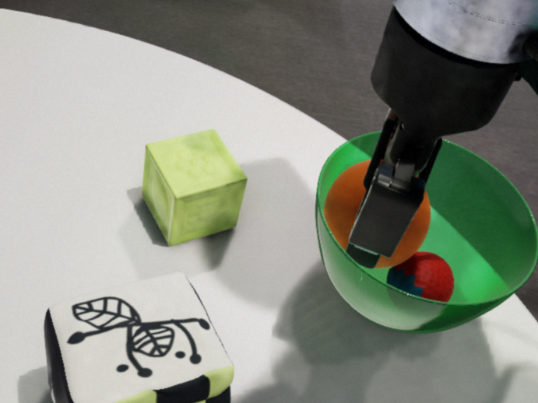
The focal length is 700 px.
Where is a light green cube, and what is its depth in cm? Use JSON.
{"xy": [192, 169], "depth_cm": 48.4}
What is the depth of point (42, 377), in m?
0.416
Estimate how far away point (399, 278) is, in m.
0.478
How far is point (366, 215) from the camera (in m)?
0.385
